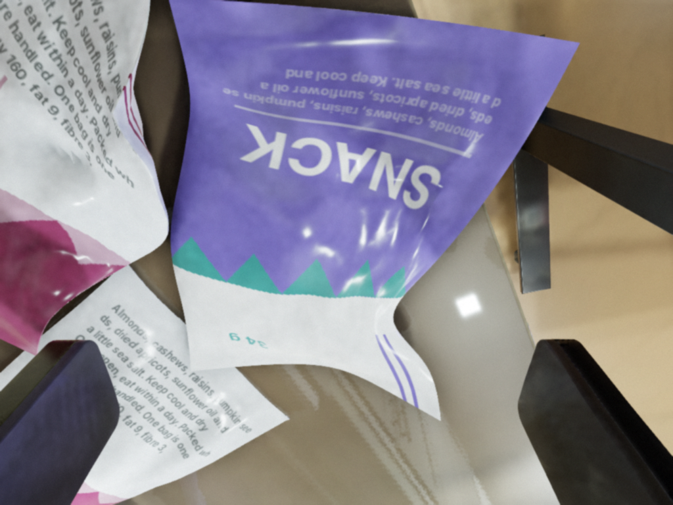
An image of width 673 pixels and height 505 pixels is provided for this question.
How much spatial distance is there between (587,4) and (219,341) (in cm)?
111.0

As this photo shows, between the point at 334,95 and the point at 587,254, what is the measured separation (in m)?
1.32

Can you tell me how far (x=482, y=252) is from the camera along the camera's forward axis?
0.10 metres

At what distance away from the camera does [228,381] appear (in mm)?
124

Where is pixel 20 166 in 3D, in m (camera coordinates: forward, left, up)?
(0.069, 0.058, 0.016)

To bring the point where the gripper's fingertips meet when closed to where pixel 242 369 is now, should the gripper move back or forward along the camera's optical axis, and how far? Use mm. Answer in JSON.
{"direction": "forward", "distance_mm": 35}

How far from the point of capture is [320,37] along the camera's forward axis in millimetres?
70

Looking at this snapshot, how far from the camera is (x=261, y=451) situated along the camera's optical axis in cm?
14.5

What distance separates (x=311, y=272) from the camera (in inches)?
3.33

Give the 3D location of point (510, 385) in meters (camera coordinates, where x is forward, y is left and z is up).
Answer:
(0.128, -0.059, -0.045)

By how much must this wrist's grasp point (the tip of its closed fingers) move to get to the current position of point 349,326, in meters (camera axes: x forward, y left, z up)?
(0.005, -0.007, 0.000)

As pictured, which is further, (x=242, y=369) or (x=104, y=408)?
(x=242, y=369)

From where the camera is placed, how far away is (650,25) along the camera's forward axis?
0.86m

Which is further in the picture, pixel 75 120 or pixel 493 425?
pixel 493 425

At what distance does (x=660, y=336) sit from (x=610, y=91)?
89.6 cm

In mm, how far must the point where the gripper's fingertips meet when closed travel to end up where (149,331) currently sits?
56

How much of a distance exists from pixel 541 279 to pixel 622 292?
1.182 ft

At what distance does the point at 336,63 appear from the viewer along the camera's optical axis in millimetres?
72

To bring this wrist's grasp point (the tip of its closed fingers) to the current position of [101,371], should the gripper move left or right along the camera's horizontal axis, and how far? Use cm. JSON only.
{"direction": "left", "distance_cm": 4.2}

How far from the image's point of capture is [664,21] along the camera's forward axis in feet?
2.82

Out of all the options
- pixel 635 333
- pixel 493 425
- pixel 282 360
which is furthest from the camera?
pixel 635 333

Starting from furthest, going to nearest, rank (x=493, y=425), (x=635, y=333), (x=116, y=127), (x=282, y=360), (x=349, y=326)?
(x=635, y=333) → (x=493, y=425) → (x=282, y=360) → (x=349, y=326) → (x=116, y=127)

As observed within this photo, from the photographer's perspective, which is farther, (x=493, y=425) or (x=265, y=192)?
(x=493, y=425)

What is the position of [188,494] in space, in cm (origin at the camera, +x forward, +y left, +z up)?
(15.8, 6.2, -10.1)

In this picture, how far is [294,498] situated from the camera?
0.525 ft

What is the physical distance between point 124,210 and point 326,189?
4.1 cm

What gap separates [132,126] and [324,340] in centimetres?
6.3
